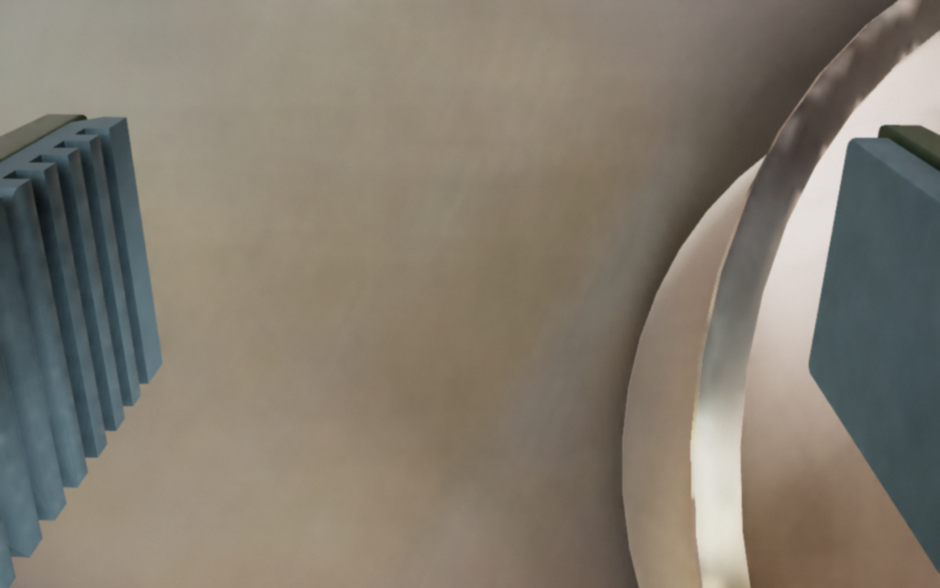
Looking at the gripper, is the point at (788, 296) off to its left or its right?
right

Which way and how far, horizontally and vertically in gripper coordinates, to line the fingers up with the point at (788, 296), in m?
0.066 right, 0.052 down

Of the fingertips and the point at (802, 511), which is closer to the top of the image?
The fingertips

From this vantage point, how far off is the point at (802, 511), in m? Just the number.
0.194

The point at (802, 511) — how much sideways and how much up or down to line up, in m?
0.067 right, 0.090 down

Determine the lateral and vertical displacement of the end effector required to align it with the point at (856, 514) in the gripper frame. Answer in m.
0.080 right, 0.092 down

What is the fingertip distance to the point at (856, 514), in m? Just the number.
0.148

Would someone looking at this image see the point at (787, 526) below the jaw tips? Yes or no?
Yes

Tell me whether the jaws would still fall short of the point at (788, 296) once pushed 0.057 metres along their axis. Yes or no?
Yes

